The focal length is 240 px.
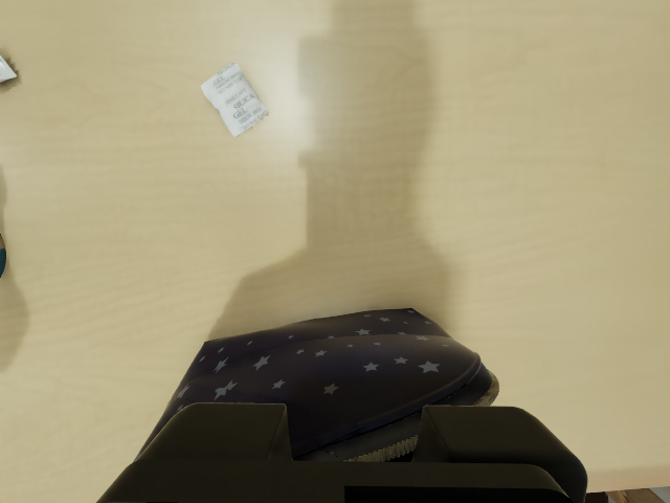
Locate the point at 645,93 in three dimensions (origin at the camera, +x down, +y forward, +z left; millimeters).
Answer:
(-123, 184, -243)

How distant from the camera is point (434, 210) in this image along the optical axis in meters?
0.19

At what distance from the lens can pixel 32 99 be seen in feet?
0.63

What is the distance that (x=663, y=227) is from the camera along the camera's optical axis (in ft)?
0.62

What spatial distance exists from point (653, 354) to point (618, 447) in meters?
0.08

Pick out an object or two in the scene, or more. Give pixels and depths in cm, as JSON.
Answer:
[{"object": "small white silica gel sachet", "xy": [236, 112], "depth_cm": 18.6}]

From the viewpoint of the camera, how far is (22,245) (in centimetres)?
19.6

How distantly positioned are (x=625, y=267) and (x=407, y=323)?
0.620ft

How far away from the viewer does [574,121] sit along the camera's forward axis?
18.6 centimetres

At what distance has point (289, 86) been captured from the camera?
0.616 feet

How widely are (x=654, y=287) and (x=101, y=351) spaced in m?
0.46

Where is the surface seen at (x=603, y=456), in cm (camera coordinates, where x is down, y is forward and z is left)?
(17.2, 19.8, -22.5)

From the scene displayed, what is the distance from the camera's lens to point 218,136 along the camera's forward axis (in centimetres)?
19.0

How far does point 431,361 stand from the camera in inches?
4.26

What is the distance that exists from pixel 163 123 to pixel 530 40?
297 millimetres
